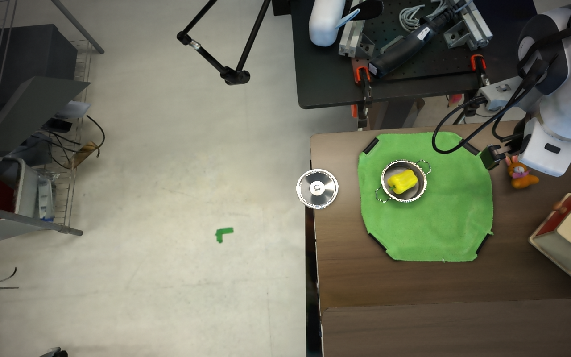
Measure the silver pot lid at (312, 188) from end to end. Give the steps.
Actual size ≈ 9.9 cm
Opposite edges: (296, 188), (338, 188)
Apparent size = 338 - 296 = 42 px
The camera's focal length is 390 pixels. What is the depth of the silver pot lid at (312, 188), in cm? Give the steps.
Distance = focal length * actual size / apparent size = 390 * 9.9 / 42 = 91.9 cm
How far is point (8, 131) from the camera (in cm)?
136.0
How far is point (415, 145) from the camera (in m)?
0.919
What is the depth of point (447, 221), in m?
0.862
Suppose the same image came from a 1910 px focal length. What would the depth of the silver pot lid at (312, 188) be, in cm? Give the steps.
Distance = focal length * actual size / apparent size = 1910 * 9.9 / 42 = 450.2 cm
